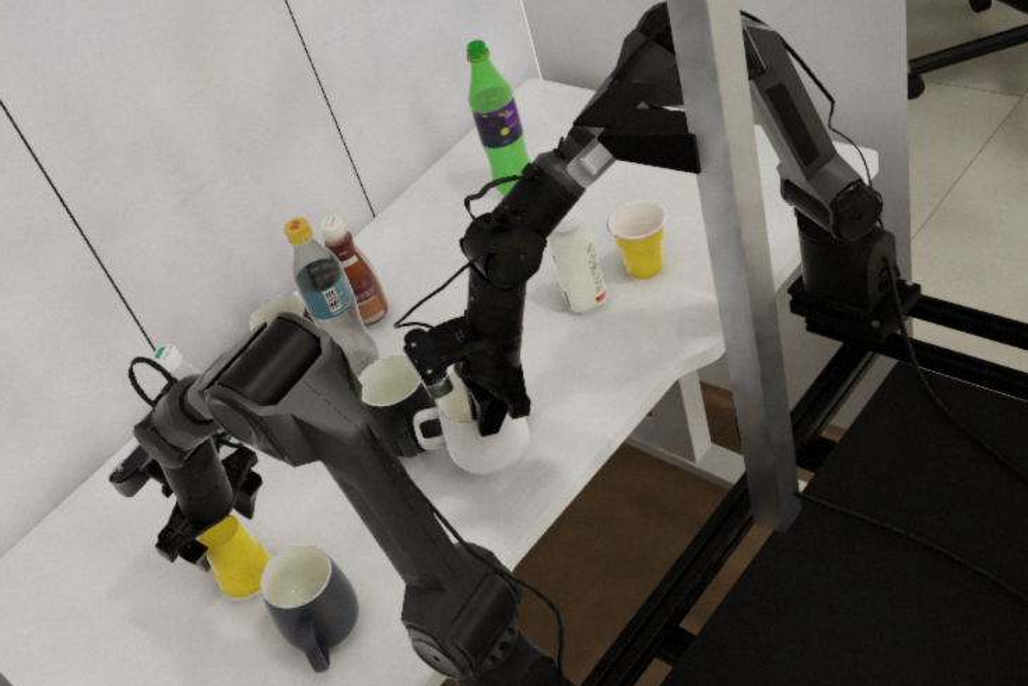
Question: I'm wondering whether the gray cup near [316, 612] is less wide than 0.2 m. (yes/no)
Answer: yes

